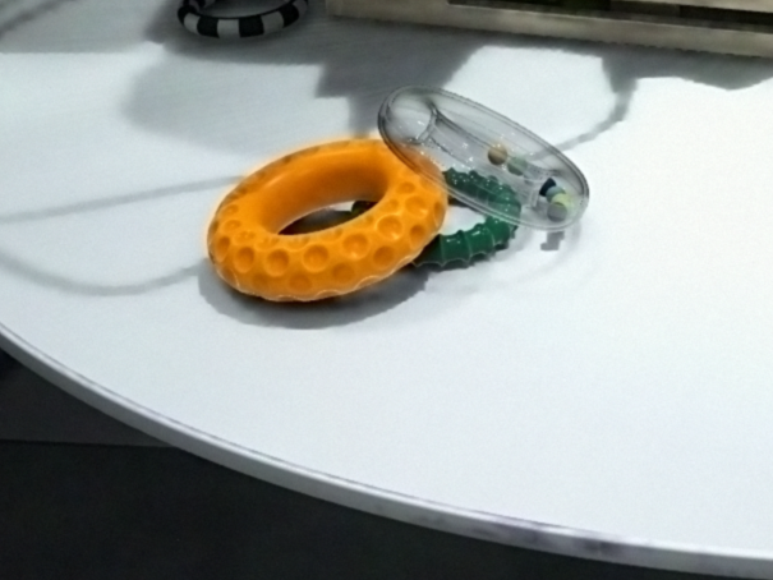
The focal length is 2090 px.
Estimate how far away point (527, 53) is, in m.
0.919
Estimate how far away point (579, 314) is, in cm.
71.6
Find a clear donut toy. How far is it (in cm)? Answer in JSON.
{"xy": [431, 128], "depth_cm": 72.8}
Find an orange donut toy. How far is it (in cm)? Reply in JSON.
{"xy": [385, 234], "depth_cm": 71.8}
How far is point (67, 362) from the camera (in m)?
0.708
